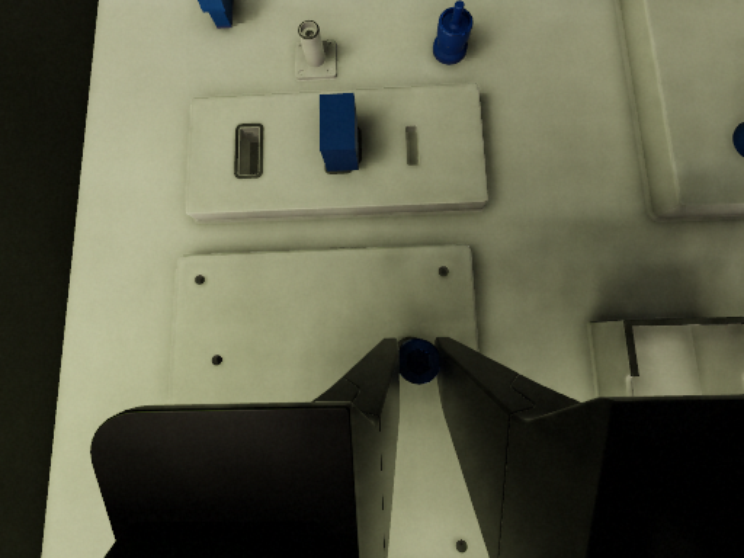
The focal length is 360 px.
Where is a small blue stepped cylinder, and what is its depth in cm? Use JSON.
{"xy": [448, 37], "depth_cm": 14.0}
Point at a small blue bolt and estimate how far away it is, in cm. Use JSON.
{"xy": [426, 362], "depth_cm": 10.6}
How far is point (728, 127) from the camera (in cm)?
13.0
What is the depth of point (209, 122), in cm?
14.4
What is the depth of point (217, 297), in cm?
13.3
